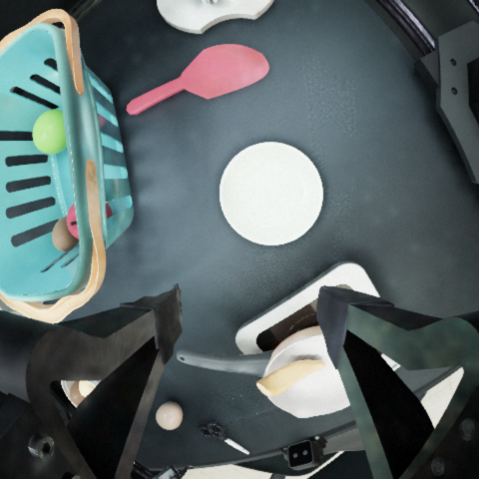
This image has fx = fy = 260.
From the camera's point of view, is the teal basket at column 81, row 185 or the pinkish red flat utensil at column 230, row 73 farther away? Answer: The pinkish red flat utensil is farther.
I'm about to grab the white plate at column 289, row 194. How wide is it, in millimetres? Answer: It's about 98 millimetres across.
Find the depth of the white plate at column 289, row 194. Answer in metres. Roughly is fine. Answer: Approximately 0.24 metres.
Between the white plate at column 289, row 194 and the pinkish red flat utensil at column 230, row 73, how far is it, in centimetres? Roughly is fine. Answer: Around 14 centimetres, point to point.
